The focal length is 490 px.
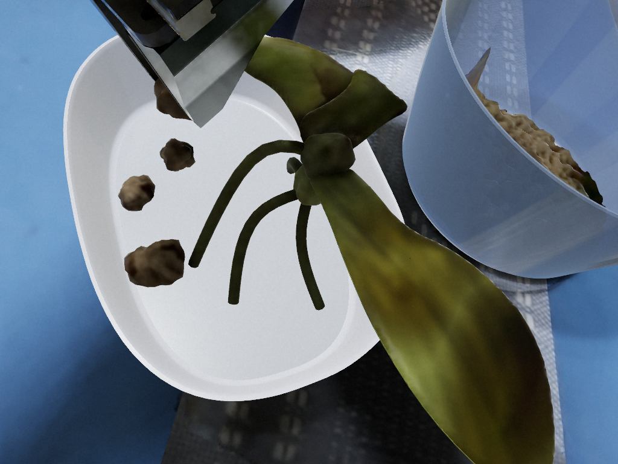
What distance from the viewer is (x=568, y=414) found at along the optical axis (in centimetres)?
23.4

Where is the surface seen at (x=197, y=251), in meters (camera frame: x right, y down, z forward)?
(-0.047, 0.008, 0.204)

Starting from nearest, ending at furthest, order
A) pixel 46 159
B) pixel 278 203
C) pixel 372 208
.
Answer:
pixel 372 208 → pixel 278 203 → pixel 46 159

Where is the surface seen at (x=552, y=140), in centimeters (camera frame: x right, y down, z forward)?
(15.7, -5.9, 31.3)

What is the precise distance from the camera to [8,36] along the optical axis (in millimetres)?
251

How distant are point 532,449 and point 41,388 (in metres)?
0.166

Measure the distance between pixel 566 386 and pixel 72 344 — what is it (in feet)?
0.751

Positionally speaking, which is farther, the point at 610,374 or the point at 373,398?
the point at 610,374

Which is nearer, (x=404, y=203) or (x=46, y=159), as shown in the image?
(x=46, y=159)

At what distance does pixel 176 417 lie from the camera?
0.188 m

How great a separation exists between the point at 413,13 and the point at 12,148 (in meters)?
0.277

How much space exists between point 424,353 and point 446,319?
14 millimetres

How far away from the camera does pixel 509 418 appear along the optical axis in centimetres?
12.3

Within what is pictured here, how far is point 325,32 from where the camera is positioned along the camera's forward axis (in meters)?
0.317

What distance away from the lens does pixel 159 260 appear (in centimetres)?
19.4

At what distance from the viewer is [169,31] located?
0.110m

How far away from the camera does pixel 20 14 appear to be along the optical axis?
25.9 centimetres
